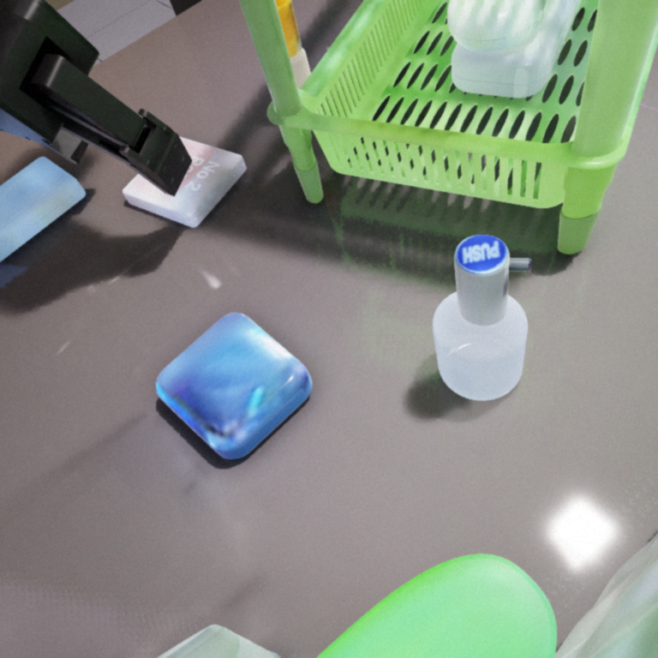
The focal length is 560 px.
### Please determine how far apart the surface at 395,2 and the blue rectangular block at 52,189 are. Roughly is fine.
roughly 29 centimetres

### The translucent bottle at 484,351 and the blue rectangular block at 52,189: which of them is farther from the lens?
the blue rectangular block

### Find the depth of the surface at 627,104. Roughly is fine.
roughly 24 centimetres

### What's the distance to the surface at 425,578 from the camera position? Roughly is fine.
roughly 11 centimetres

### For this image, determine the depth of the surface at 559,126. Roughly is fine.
roughly 35 centimetres

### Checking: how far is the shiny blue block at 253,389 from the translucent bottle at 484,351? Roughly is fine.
roughly 12 centimetres

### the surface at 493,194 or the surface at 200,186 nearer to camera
the surface at 493,194

